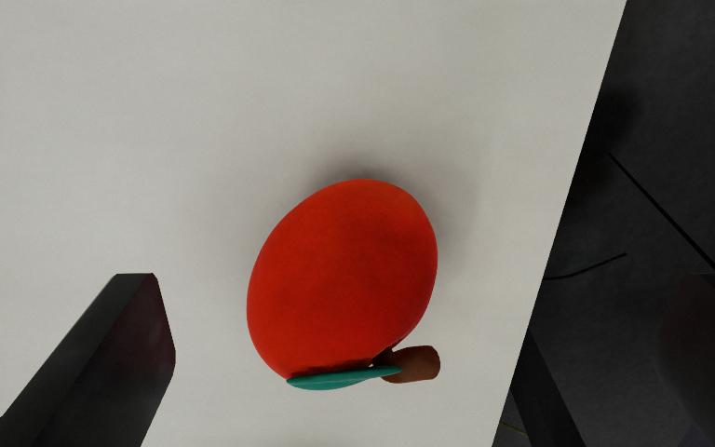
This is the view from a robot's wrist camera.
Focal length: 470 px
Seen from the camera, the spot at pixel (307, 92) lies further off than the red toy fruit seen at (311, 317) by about 32 mm.
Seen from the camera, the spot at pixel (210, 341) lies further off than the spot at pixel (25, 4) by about 77 mm.
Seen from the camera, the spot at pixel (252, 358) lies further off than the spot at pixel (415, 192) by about 46 mm.
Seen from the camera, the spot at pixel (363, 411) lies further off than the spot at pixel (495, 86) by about 88 mm.
